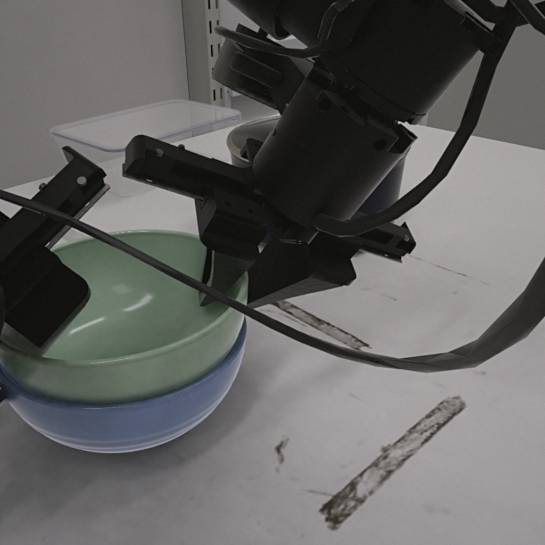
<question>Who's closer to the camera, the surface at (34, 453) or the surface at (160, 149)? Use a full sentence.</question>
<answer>Out of the surface at (34, 453) and the surface at (160, 149), closest to the camera is the surface at (160, 149).</answer>
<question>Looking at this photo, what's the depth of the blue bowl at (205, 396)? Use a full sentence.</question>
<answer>In camera coordinates, the blue bowl at (205, 396) has a depth of 26 cm.</answer>
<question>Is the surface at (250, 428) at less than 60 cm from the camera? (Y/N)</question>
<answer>Y</answer>
